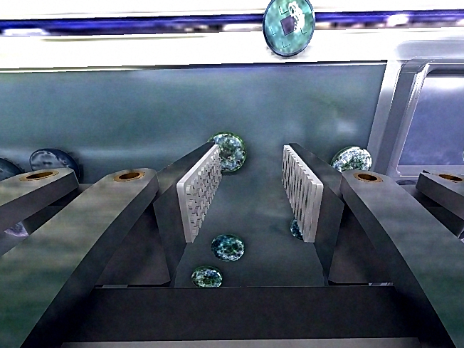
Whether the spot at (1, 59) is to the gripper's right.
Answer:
No
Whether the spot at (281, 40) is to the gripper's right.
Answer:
Yes
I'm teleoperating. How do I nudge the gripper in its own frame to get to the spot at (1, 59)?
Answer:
14.6 cm left; 5.7 cm up; 2.5 cm forward
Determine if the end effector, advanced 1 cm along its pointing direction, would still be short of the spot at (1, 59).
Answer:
Yes
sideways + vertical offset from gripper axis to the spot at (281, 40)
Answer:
1.7 cm right; 6.5 cm up
